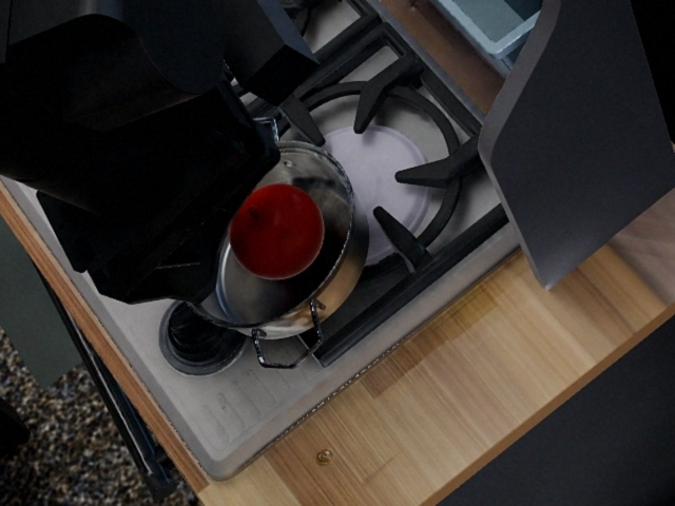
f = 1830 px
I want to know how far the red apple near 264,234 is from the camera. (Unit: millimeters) 859 millimeters.
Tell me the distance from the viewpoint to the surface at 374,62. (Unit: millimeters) 956 millimeters.
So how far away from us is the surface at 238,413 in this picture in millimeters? 891 millimeters.
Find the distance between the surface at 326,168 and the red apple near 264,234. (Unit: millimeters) 53 millimeters.
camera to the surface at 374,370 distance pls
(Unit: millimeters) 893 millimeters.
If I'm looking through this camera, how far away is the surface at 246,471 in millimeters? 890 millimeters.
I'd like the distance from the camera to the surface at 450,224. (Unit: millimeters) 901 millimeters.
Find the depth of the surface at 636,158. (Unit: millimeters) 844 millimeters.
